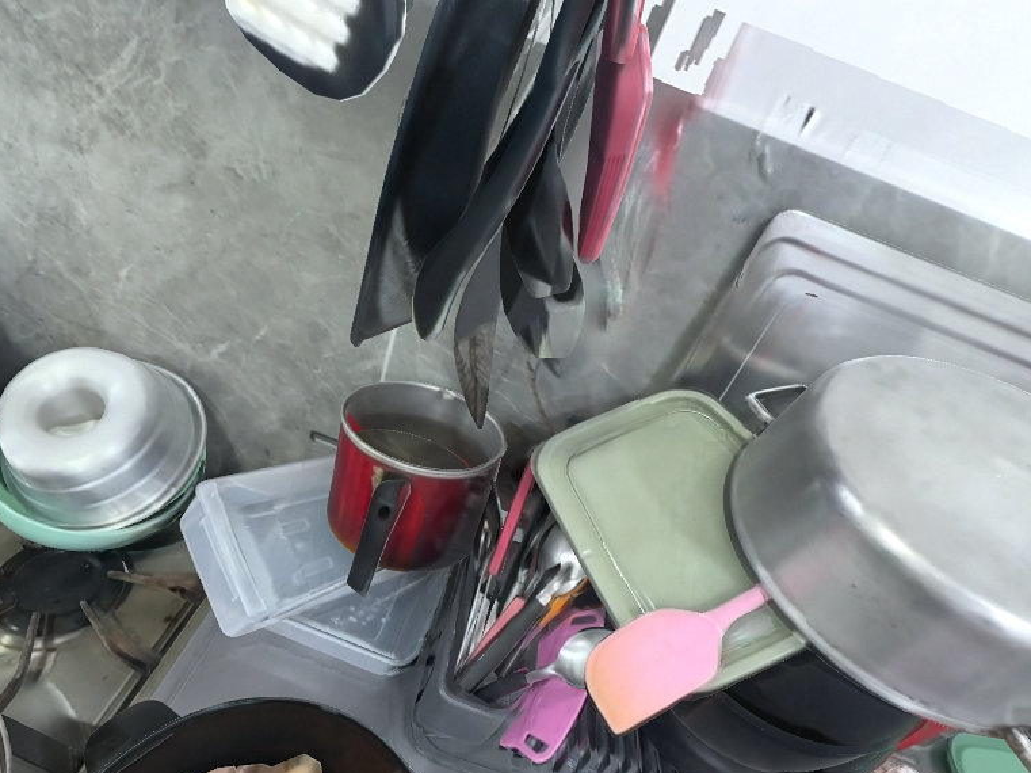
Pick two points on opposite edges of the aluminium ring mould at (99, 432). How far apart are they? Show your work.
Real span ≈ 15.6 cm
Edges: (79, 525), (117, 352)
Span in pixels = √((117 - 79)² + (525 - 352)²) = 177 px
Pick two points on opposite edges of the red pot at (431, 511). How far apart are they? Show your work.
Real span ≈ 16.7 cm
Edges: (403, 572), (429, 383)
Span in pixels = √((429 - 403)² + (572 - 383)²) = 191 px
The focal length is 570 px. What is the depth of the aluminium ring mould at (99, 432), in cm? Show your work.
Distance = focal length × real span / span in pixels = 570 × 15.6 / 177 = 50.2 cm
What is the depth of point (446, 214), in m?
0.18
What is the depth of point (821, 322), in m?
0.42
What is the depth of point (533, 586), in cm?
44.2
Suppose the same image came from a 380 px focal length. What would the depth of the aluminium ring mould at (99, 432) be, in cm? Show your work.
Distance = focal length × real span / span in pixels = 380 × 15.6 / 177 = 33.5 cm
